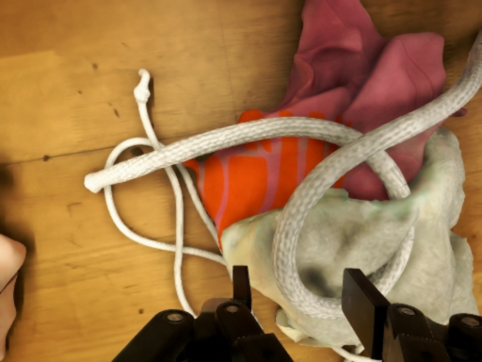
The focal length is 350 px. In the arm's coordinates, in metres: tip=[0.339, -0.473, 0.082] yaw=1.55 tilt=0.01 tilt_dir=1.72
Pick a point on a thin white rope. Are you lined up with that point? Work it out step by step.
Thin white rope: pixel (178, 250)
Going straight down, the gripper lands at: (288, 266)
Error right in the image ≈ -0.072 m
Error up in the image ≈ -0.024 m (as if seen from straight overhead; perspective puts the point's pixel above the landing spot)
Image right, in the arm's axes = (cos(yaw), sin(yaw)) = (cos(1.55), sin(1.55)) = (0.021, 1.000)
Image up, in the arm's axes = (-sin(yaw), cos(yaw)) = (-1.000, 0.021)
Move = error right · image right + error up · image up = -0.072 · (0.021, 1.000) + (-0.024) · (-1.000, 0.021) = (0.022, -0.073) m
New position = tip + move = (0.339, -0.473) + (0.022, -0.073) = (0.361, -0.546) m
Distance to move = √(0.022² + (-0.073)²) = 0.076 m
Lined up (within 0.02 m)? 0.076 ≥ 0.02, so no
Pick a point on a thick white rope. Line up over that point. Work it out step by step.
Thick white rope: pixel (243, 132)
Going straight down, the gripper lands at: (288, 266)
Error right in the image ≈ -0.024 m
Error up in the image ≈ 0.069 m
Image right, in the arm's axes = (cos(yaw), sin(yaw)) = (cos(1.55), sin(1.55)) = (0.021, 1.000)
Image up, in the arm's axes = (-sin(yaw), cos(yaw)) = (-1.000, 0.021)
Move = error right · image right + error up · image up = -0.024 · (0.021, 1.000) + 0.069 · (-1.000, 0.021) = (-0.070, -0.023) m
New position = tip + move = (0.339, -0.473) + (-0.070, -0.023) = (0.269, -0.496) m
Distance to move = √((-0.070)² + (-0.023)²) = 0.074 m
Lined up before moving (within 0.02 m)? 0.074 ≥ 0.02, so no
